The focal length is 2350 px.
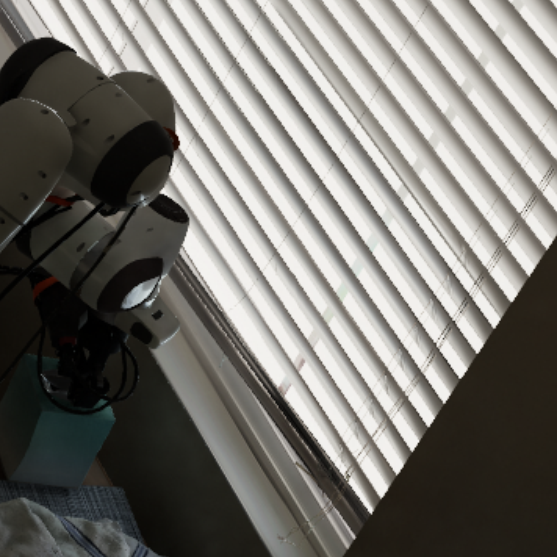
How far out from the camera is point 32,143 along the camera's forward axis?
2436mm

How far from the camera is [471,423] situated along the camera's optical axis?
109.55 inches

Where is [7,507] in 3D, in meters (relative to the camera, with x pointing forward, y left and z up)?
(3.044, 0.353, -0.298)

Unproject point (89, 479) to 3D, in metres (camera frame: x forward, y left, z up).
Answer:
(3.218, 0.259, -0.276)

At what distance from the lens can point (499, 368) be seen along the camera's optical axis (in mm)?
2746

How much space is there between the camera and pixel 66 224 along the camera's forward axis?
2.892 metres

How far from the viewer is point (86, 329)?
302.9cm

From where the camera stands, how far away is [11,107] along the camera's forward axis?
2453 mm

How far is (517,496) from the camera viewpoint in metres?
2.720

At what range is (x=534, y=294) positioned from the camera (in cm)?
270.2

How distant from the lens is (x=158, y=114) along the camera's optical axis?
2.614 meters
